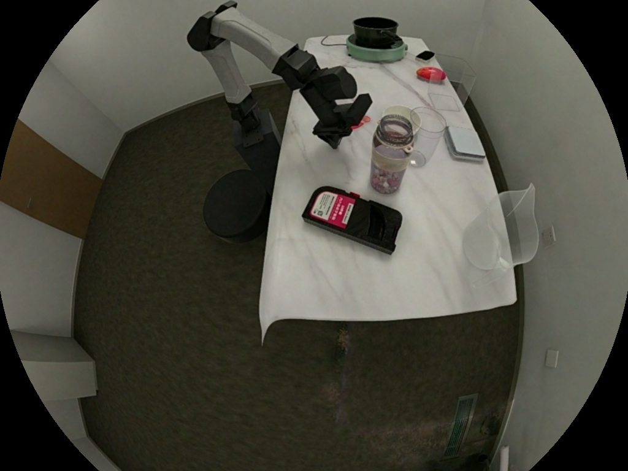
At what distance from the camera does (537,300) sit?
0.751 metres

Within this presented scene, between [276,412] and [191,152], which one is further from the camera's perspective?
[191,152]

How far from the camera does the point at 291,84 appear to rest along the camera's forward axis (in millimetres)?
375

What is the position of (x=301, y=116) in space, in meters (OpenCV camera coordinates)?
(-0.041, -0.388, 0.646)

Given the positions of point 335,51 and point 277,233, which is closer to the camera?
point 277,233

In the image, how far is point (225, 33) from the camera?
29.0 cm

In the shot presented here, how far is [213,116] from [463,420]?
3.205 meters

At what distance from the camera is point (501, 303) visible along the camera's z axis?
1.232ft

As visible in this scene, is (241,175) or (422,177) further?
(241,175)

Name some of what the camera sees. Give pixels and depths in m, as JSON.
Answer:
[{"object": "translucent plastic pitcher", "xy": [519, 237], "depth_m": 0.347}, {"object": "black saucepan", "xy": [373, 29], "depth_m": 0.580}, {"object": "transparent candy jar", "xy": [385, 144], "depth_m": 0.353}, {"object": "clear square container", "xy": [454, 81], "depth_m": 0.442}, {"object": "green induction cooker", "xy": [370, 53], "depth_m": 0.662}]

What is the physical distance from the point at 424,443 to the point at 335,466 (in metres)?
0.559

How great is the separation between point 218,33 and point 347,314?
67.2cm

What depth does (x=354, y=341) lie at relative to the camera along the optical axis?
3.477 feet

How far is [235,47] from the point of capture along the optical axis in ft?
4.573

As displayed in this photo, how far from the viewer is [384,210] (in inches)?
18.34

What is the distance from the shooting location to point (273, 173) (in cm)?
85.8

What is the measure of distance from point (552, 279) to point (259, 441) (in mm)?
1955

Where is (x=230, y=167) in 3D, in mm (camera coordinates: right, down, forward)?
(-643, -524, 1562)
